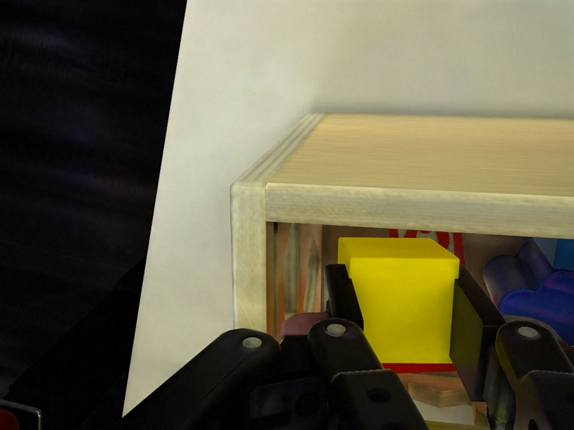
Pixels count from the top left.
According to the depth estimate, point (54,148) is 113.7 centimeters from the camera.
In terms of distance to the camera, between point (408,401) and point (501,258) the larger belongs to point (501,258).
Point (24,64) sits 109.6 centimeters from the camera.
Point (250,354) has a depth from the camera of 11.5 centimeters.
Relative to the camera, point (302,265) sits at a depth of 21.6 centimeters.
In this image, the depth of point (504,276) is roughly 24.4 centimeters.
